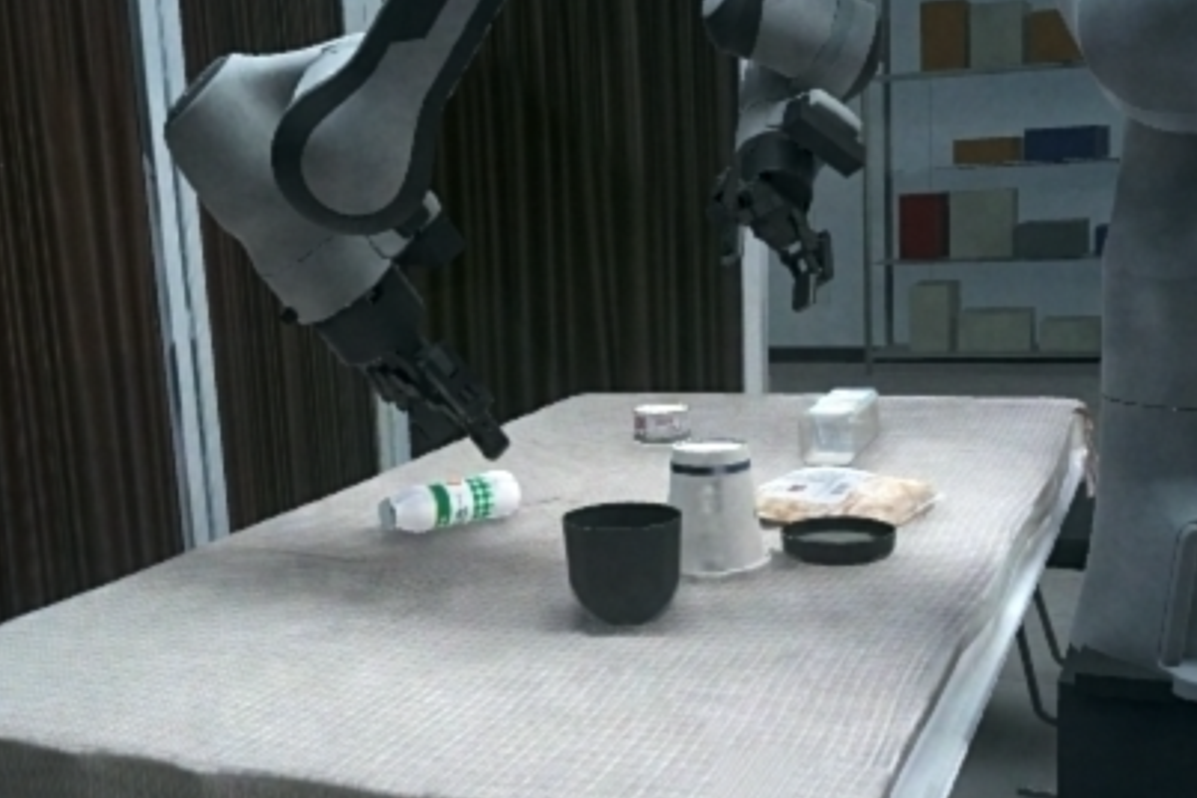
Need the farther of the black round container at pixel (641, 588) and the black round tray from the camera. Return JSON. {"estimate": "black round tray"}
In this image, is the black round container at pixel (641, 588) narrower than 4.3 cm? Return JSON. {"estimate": false}
